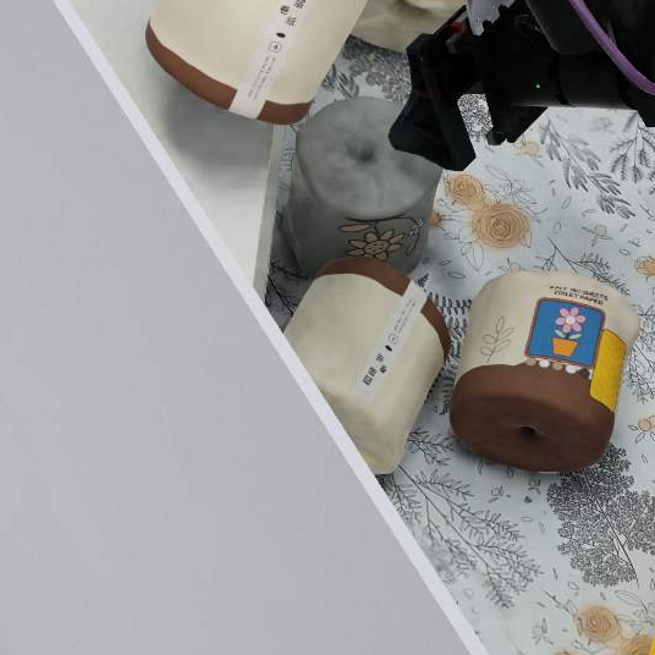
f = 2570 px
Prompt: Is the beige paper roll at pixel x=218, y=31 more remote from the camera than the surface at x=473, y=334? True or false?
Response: false

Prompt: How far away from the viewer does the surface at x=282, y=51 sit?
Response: From the lens, the surface at x=282, y=51 is about 4.9 feet away.

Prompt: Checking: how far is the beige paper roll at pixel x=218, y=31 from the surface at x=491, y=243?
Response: The distance of the beige paper roll at pixel x=218, y=31 from the surface at x=491, y=243 is about 1.7 feet.

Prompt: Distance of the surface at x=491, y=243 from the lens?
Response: The z-distance from the camera to the surface at x=491, y=243 is 6.5 feet.

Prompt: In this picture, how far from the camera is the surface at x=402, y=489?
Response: Looking through the camera, the surface at x=402, y=489 is about 6.1 feet away.

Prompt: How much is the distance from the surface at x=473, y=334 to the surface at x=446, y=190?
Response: The actual distance between the surface at x=473, y=334 and the surface at x=446, y=190 is close to 0.6 feet.

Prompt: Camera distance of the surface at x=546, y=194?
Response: The distance from the camera to the surface at x=546, y=194 comes out to 6.6 feet.

